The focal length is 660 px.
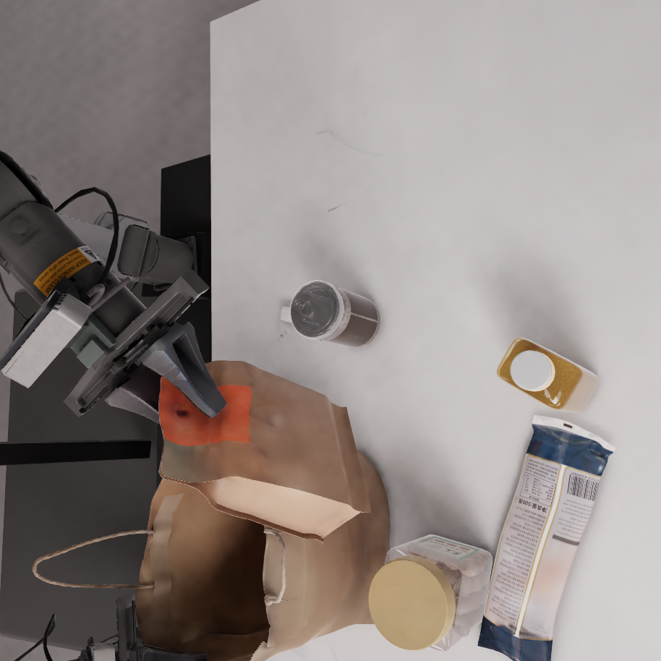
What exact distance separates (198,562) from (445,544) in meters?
0.308

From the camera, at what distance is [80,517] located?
1273 millimetres

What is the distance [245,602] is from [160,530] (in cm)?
17.0

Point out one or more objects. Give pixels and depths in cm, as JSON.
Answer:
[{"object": "food packet", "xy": [557, 466], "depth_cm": 76.9}, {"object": "pouch", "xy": [305, 440], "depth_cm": 54.8}, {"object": "bottle cap", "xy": [526, 372], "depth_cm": 67.2}, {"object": "dark can", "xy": [317, 318], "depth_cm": 84.5}, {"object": "clear jar", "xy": [408, 615], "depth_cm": 70.1}]

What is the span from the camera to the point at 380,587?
72.1 cm

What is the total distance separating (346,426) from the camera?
1.994ft

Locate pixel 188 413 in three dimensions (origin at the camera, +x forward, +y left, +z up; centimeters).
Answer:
(52.7, 11.3, -6.6)

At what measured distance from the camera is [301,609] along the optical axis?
69.5 cm

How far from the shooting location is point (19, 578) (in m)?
1.338

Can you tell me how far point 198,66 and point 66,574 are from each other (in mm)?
1672

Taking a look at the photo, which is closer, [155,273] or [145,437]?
[155,273]

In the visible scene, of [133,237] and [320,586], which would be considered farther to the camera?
[133,237]

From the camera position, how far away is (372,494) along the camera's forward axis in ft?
2.835

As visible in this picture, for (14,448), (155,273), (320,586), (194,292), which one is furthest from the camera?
(155,273)

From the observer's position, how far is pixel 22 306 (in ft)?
4.736

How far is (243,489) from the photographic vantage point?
517mm

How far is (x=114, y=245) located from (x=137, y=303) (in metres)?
0.047

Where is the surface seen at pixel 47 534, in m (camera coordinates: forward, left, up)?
(1.313, 0.561, -0.403)
